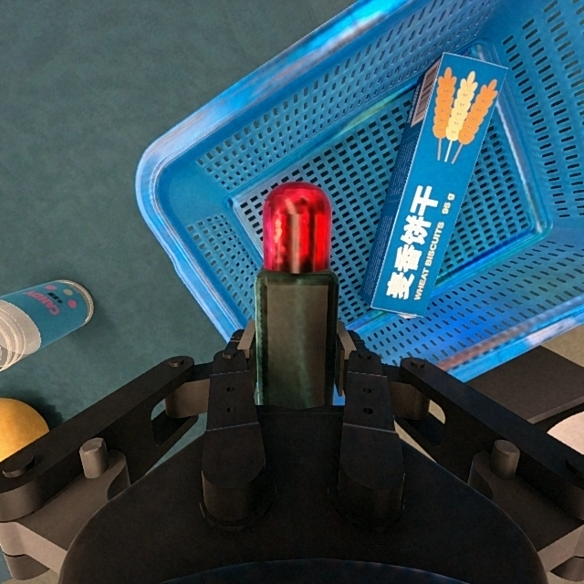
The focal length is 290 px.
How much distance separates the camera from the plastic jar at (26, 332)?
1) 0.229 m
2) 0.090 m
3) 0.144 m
1)
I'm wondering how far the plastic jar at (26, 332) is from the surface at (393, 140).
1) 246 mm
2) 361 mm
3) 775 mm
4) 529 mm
2)
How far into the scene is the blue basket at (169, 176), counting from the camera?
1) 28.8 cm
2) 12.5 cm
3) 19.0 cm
3)
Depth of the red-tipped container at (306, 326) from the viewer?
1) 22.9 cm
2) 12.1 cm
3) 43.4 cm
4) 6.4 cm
2)
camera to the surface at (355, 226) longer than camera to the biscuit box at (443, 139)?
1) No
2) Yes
2)
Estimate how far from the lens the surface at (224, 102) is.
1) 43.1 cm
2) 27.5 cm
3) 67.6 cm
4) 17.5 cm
4)
